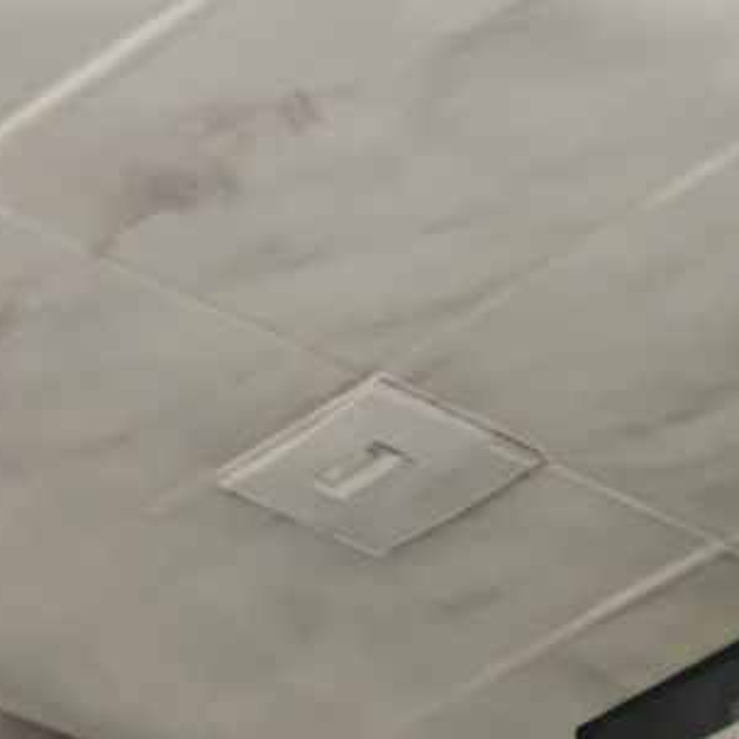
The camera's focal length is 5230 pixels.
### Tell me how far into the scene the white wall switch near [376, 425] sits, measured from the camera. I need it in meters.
Around 2.56 m.

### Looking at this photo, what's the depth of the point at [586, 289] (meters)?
Looks like 2.49 m.

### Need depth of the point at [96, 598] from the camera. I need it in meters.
The camera is 2.70 m from the point at [96, 598].

